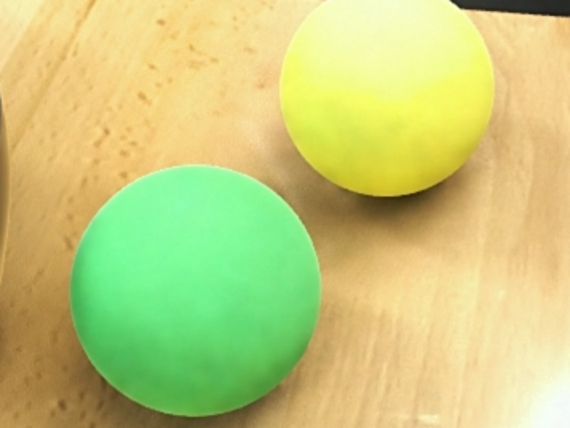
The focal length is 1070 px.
Camera-to-green ball seen at column 168, row 310 range? Answer in cm. Leave out the unit.
23.0
Camera-to-spot at column 457, row 334 range? Answer in cm. Leave out the unit.
27.7
Camera-to-spot at column 277, row 85 range? Answer in cm. Leave out the unit.
34.6
